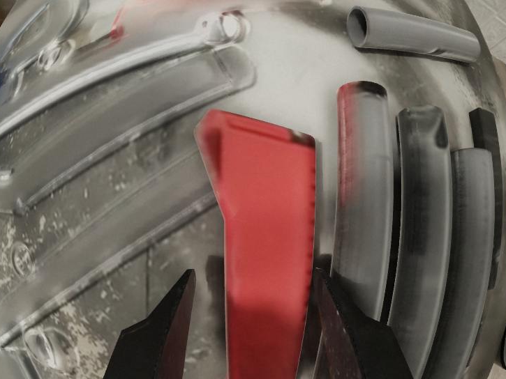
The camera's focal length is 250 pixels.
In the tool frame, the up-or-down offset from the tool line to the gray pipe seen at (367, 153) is 4 centimeters up.
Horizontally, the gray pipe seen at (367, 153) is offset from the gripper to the right.
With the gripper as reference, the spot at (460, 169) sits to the right.
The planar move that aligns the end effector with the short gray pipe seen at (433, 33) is 9 centimeters to the right and 10 centimeters up.
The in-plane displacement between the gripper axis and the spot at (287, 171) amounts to 1 centimeter to the right and 3 centimeters up.
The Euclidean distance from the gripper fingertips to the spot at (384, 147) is 6 centimeters.
